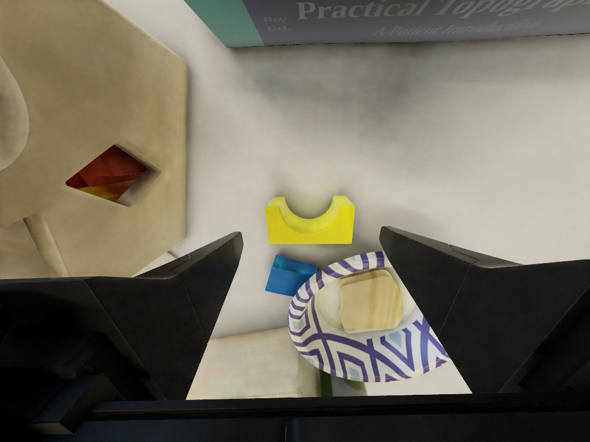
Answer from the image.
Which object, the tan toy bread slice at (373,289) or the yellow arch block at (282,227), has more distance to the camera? That's the tan toy bread slice.
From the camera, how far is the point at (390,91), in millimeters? 112 millimeters from the camera.
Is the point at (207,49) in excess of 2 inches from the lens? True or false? true
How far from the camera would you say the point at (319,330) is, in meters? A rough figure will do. I'd estimate 0.18 meters.
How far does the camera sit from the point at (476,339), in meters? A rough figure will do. That's 0.06 meters.
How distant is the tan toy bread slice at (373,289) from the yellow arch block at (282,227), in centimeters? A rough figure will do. About 11 centimeters.
